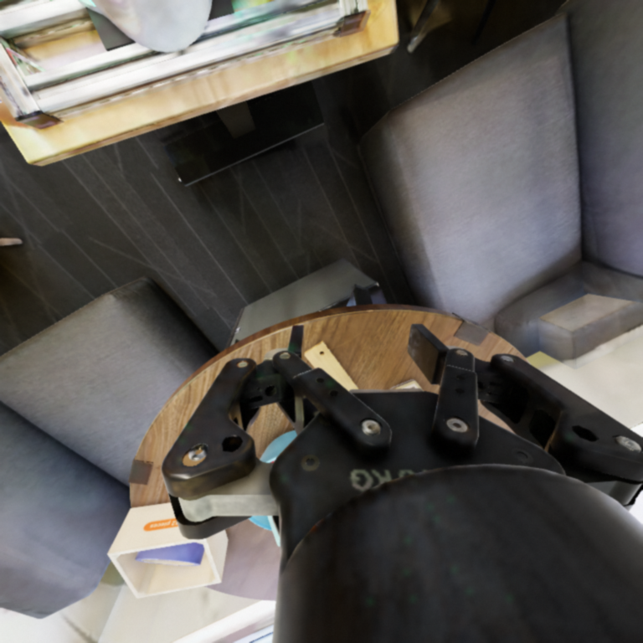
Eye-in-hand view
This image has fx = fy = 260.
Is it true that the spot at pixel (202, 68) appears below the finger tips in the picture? No
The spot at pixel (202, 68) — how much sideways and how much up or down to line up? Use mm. Left 175 millimetres and up 262 millimetres
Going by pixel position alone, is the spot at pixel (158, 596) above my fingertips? No
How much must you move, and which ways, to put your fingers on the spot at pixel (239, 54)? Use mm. Left 121 millimetres, up 277 millimetres and forward 312 millimetres
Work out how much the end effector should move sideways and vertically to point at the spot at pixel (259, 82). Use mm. Left 102 millimetres and up 260 millimetres
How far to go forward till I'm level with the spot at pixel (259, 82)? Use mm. 345 millimetres
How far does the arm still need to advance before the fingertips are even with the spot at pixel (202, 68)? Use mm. 312 millimetres
